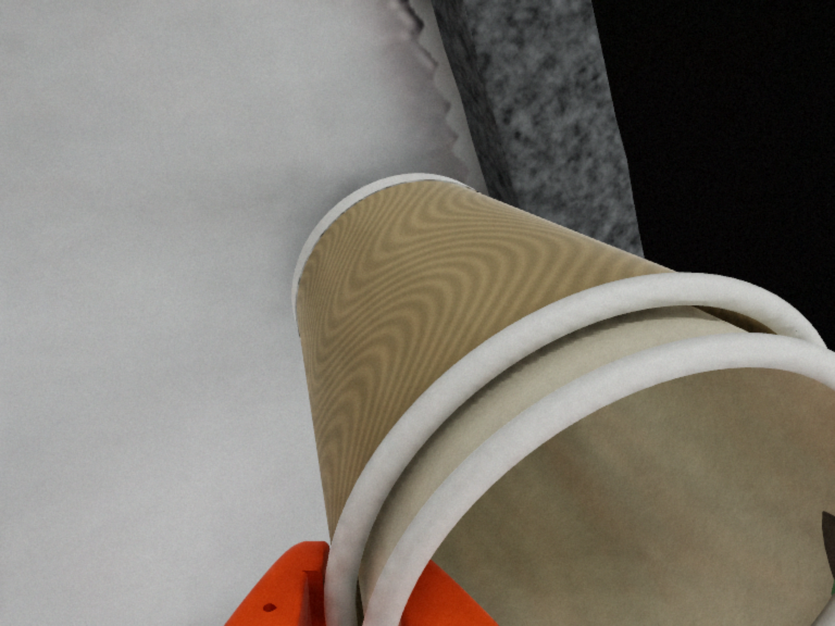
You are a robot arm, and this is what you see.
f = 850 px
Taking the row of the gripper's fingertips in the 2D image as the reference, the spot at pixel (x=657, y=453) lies above it.
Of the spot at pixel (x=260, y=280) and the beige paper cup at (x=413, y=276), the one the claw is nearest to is the beige paper cup at (x=413, y=276).
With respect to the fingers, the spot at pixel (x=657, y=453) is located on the right.
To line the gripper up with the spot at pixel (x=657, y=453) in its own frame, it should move 0.042 m right and 0.011 m down.
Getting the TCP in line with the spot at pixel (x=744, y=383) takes 0.049 m right and 0.014 m up.
